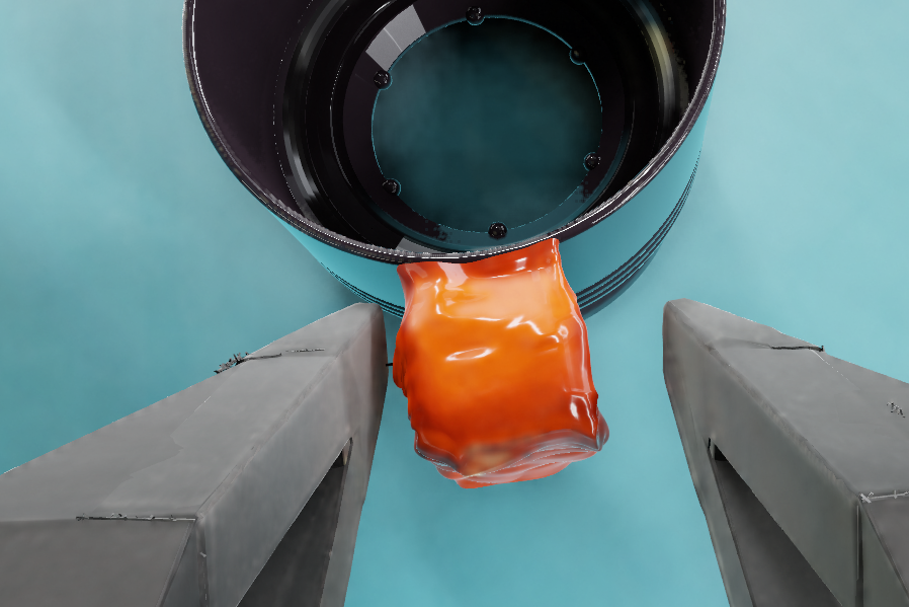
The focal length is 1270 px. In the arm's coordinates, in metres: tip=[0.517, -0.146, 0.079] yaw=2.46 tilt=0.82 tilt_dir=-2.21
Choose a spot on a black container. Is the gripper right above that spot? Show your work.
Black container: at (292, 1)
Where the gripper would land: (539, 359)
Error right in the image ≈ -0.038 m
Error up in the image ≈ 0.058 m
Image right, in the arm's axes = (cos(yaw), sin(yaw)) = (cos(2.46), sin(2.46)) = (-0.777, 0.630)
Image up, in the arm's axes = (-sin(yaw), cos(yaw)) = (-0.630, -0.777)
Move = error right * image right + error up * image up = -0.038 * (-0.777, 0.630) + 0.058 * (-0.630, -0.777) = (-0.007, -0.069) m
Target = tip + move = (0.517, -0.146) + (-0.007, -0.069) = (0.510, -0.215) m
Distance to move = sqrt((-0.007)^2 + (-0.069)^2) = 0.069 m
Lined up (within 0.02 m)? 0.069 >= 0.02, so no
